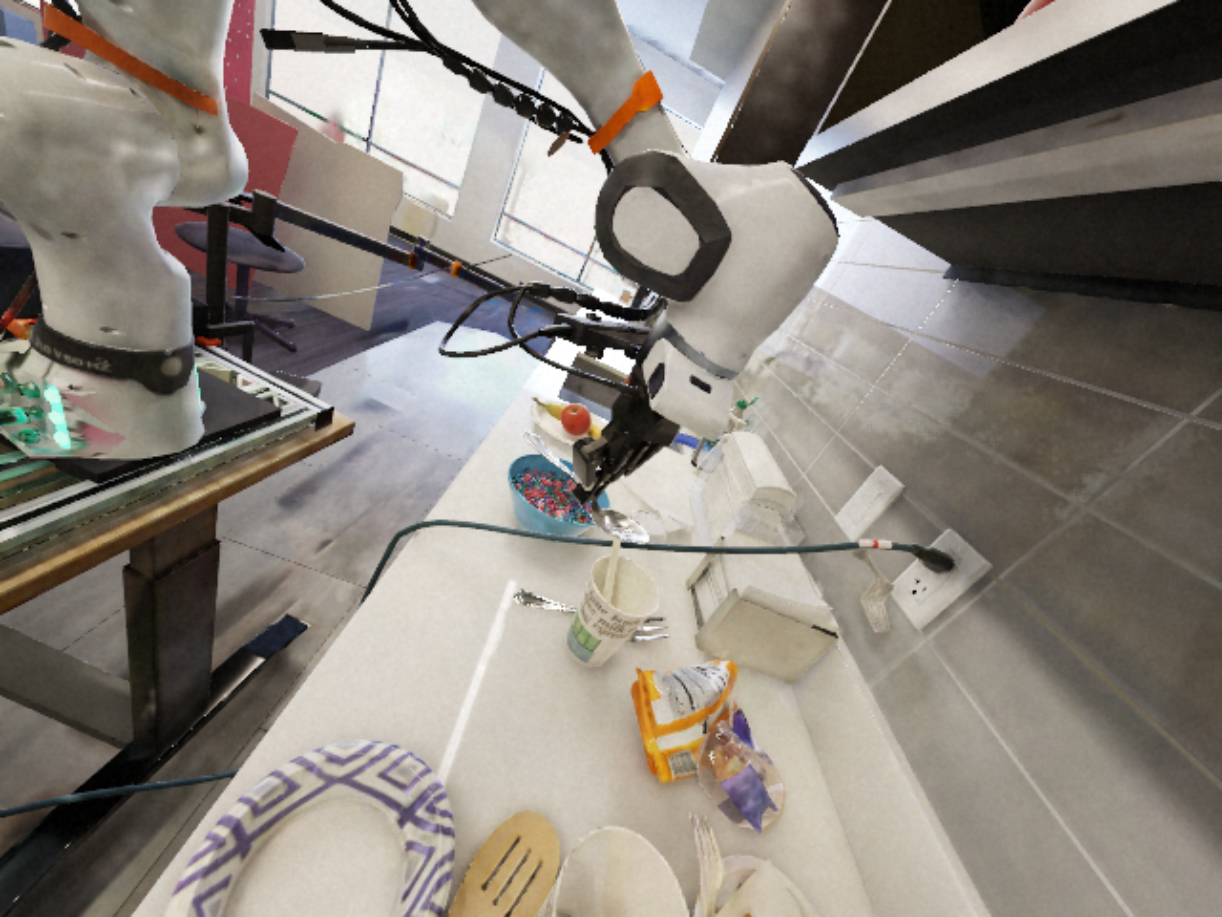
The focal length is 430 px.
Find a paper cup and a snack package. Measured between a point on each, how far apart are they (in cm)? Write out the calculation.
Paper cup: at (600, 642), depth ≈ 48.4 cm
Snack package: at (728, 761), depth ≈ 44.7 cm
Difference across the image ≈ 17.2 cm
Depth difference = 48.4 - 44.7 = 3.7 cm
Total distance = √(difference across the image² + depth difference²) = √(17.2² + 3.7²) = 17.6 cm
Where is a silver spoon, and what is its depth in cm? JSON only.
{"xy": [602, 514], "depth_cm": 49.9}
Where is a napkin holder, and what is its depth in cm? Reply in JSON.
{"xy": [770, 644], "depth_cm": 60.6}
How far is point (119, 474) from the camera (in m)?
0.50
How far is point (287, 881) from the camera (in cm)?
27.9
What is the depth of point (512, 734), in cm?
41.4
